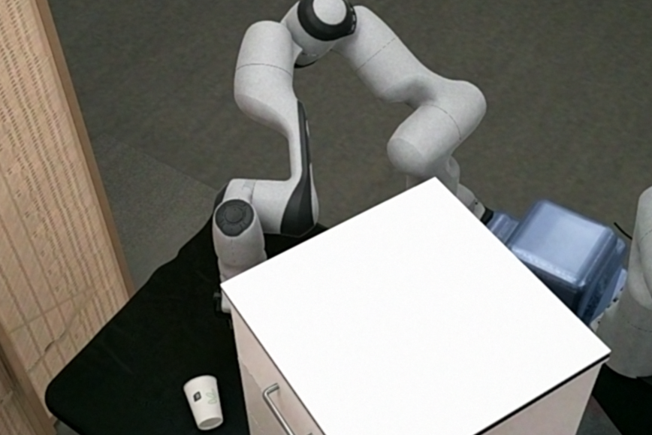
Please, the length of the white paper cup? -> 0.3 feet.
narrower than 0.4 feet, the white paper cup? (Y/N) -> Y.
